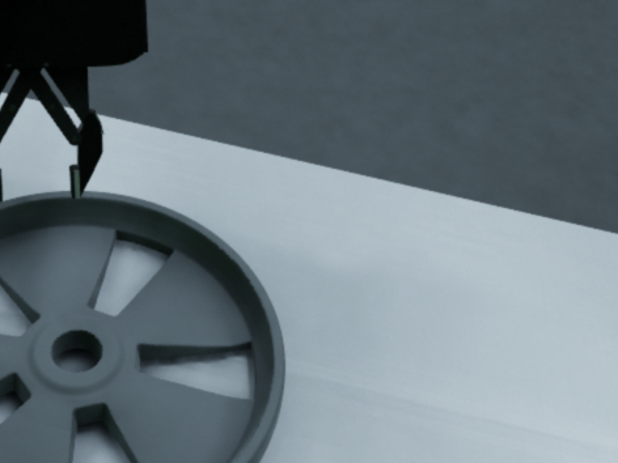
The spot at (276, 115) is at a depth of 201.2 cm.
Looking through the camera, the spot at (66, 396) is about 73.8 cm away.
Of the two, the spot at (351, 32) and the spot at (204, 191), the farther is the spot at (351, 32).
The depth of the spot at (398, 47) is 218.7 cm.
